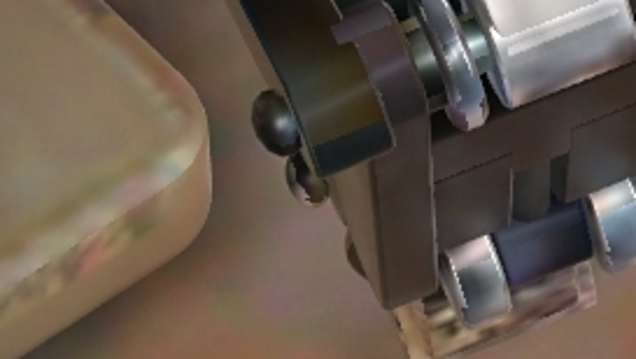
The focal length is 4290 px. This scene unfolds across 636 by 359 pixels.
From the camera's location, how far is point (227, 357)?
0.493m

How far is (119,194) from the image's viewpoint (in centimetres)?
48.7

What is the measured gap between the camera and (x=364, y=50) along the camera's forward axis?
1.020ft

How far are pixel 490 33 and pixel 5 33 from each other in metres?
0.198

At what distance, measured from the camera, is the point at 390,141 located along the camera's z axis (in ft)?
1.024

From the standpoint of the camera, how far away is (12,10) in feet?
1.655

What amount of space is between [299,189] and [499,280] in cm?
2.9

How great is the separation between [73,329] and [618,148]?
0.517 ft

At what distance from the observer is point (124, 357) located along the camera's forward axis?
493 mm

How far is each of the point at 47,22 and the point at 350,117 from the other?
0.197m

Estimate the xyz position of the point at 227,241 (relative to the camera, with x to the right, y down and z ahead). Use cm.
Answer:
(-1.1, 0.7, 50.3)

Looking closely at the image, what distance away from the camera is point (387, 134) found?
31.1cm

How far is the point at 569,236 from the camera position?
1.195 feet

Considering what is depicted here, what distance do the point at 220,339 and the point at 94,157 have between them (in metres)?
0.026

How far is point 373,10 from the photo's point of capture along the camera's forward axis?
1.026ft

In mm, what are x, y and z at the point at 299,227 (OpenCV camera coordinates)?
(-2, 6, 504)

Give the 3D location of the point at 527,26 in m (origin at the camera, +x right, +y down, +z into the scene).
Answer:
(0.015, -0.011, 0.311)
